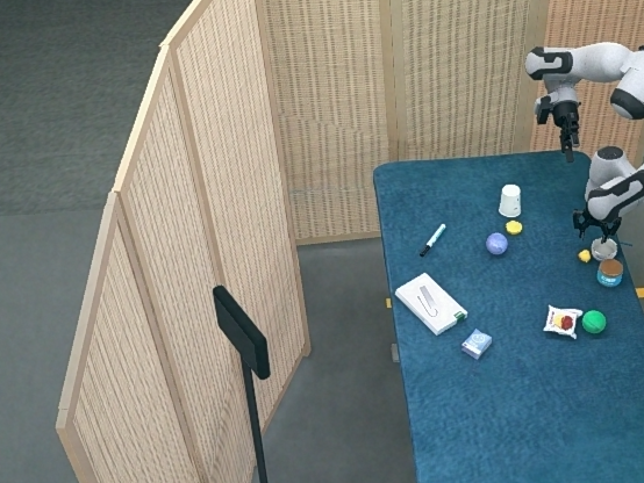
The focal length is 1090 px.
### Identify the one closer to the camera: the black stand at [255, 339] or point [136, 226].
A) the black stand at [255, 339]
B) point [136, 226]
A)

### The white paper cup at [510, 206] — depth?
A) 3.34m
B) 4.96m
A)

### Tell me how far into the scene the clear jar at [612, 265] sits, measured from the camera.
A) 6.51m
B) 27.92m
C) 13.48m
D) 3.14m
D)

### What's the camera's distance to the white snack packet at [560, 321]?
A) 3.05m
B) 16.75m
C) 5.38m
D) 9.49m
A)

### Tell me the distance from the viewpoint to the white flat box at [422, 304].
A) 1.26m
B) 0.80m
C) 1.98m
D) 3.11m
D)

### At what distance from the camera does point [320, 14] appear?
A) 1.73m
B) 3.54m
B)

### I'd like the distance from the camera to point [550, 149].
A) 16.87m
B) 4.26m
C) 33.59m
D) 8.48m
B)

